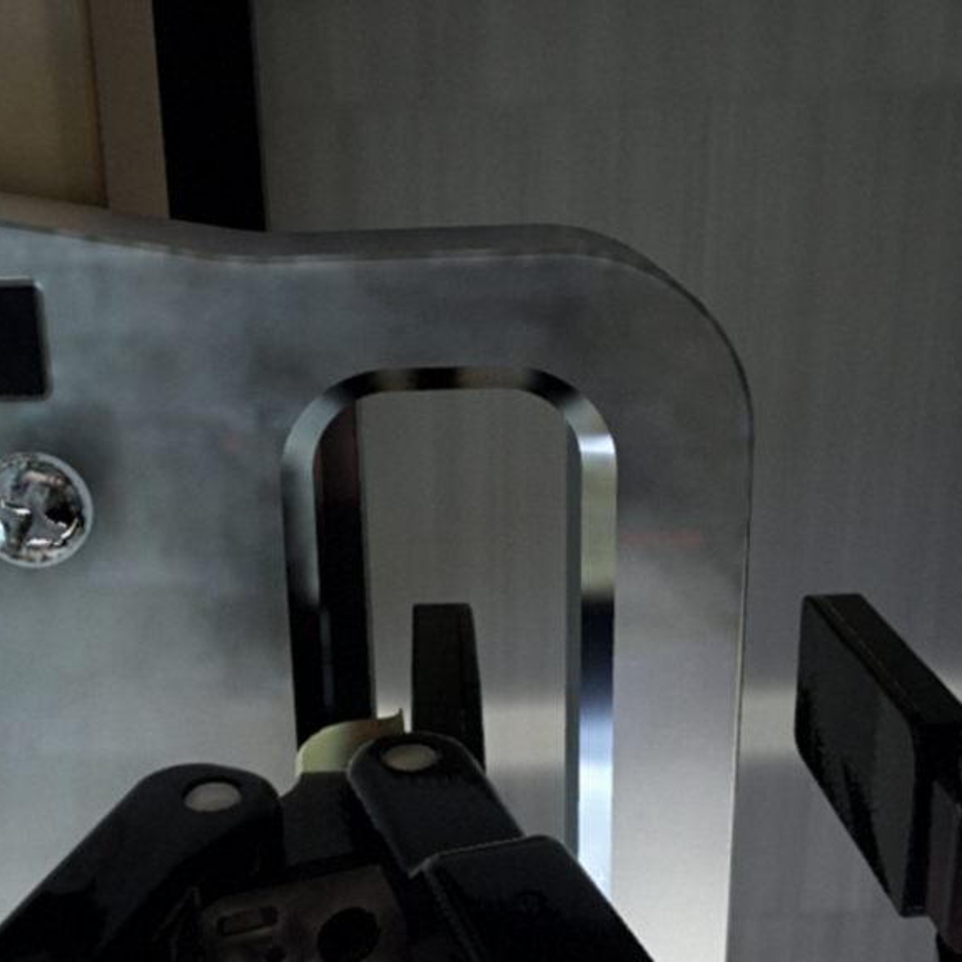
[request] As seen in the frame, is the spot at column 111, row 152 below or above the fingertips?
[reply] above
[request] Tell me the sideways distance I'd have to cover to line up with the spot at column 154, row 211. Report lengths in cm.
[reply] left: 6.4 cm
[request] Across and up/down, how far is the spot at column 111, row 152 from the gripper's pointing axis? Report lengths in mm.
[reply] left: 64 mm / up: 63 mm
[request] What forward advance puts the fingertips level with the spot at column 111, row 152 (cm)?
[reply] 0.6 cm
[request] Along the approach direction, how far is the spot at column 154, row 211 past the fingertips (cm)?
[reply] 3.0 cm
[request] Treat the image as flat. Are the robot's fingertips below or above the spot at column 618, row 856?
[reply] above
